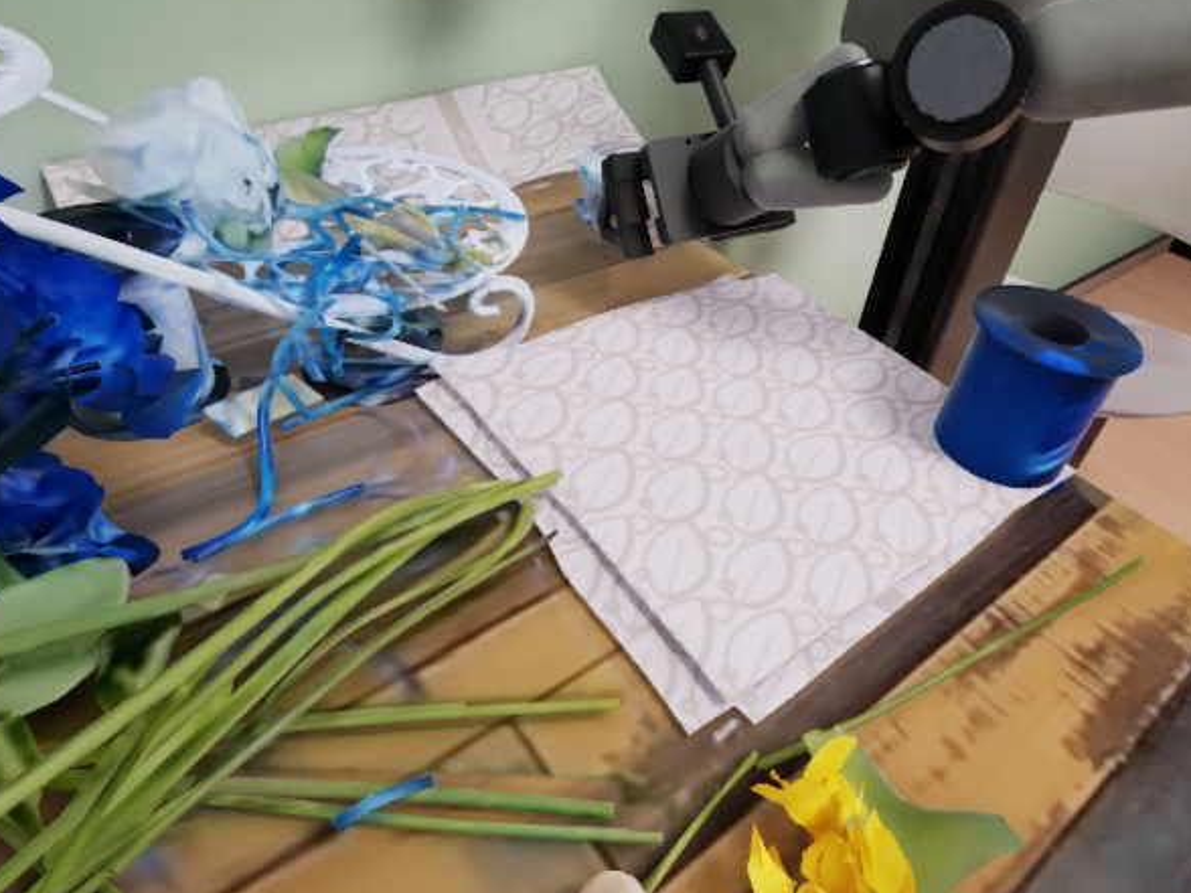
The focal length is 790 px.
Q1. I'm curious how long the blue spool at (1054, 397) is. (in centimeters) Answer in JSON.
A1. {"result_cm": 11.4}

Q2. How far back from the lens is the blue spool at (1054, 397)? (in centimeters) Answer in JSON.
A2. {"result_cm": 40.6}

